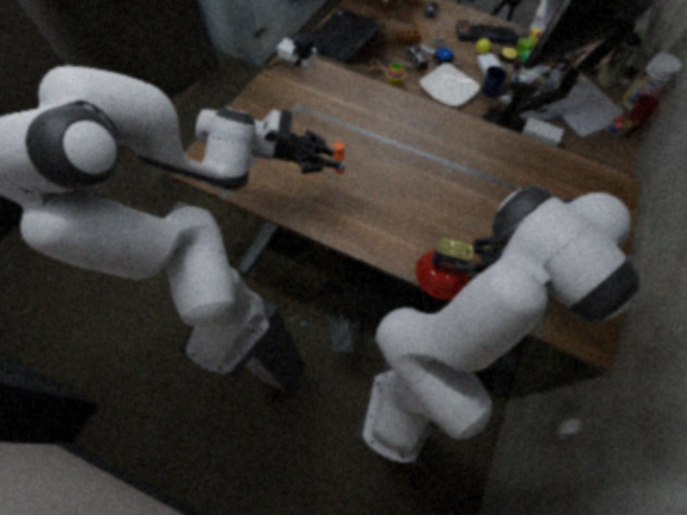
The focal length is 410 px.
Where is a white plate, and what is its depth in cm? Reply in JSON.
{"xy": [450, 92], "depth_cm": 168.4}
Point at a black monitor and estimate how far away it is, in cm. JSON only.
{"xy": [580, 23], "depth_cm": 146.8}
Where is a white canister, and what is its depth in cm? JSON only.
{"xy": [660, 69], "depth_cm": 155.1}
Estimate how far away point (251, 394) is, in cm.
182.3
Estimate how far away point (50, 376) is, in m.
1.795
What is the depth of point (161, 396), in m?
1.791
